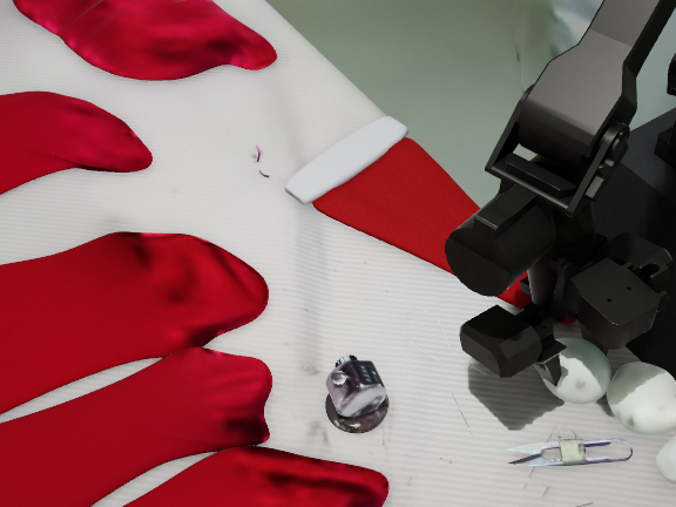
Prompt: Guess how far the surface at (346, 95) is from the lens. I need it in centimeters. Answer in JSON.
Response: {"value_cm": 111.7}

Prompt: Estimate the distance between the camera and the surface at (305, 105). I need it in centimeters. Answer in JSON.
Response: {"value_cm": 110.9}

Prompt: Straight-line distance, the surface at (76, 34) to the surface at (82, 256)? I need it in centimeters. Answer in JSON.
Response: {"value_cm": 38.4}

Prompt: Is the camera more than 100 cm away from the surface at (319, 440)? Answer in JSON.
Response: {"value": false}

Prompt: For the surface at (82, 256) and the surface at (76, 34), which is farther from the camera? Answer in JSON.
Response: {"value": "surface at (76, 34)"}

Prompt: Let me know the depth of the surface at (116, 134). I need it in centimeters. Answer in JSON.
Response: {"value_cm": 108.1}

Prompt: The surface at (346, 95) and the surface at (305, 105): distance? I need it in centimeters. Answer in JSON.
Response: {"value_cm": 5.1}

